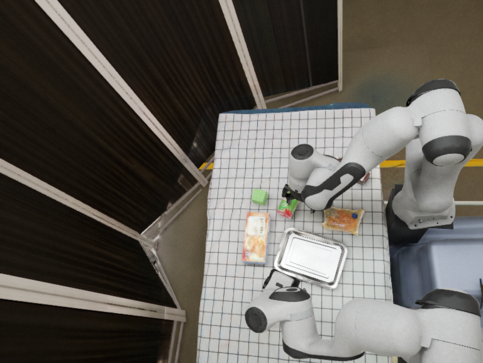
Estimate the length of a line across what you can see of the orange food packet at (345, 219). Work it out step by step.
Real size ≈ 13.8 cm
Edge pixels: (324, 215), (359, 222)
Size in pixels = sqrt((359 - 324)^2 + (222 - 215)^2) = 36 px
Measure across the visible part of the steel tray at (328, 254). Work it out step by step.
Real size ≈ 25.6 cm
Edge pixels: (279, 247), (343, 267)
Size in pixels = sqrt((343 - 279)^2 + (267 - 247)^2) = 67 px
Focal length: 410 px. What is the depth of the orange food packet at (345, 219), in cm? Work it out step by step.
Depth = focal length * real size / size in pixels = 410 * 13.8 / 36 = 157.2 cm
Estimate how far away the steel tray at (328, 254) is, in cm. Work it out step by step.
Depth = focal length * real size / size in pixels = 410 * 25.6 / 67 = 156.7 cm
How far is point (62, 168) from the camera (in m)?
1.652
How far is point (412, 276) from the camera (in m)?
1.650
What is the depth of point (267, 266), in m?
1.621
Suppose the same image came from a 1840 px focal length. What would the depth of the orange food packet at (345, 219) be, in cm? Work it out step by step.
Depth = focal length * real size / size in pixels = 1840 * 13.8 / 36 = 705.3 cm
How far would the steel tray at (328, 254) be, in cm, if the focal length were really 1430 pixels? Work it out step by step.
Depth = focal length * real size / size in pixels = 1430 * 25.6 / 67 = 546.4 cm
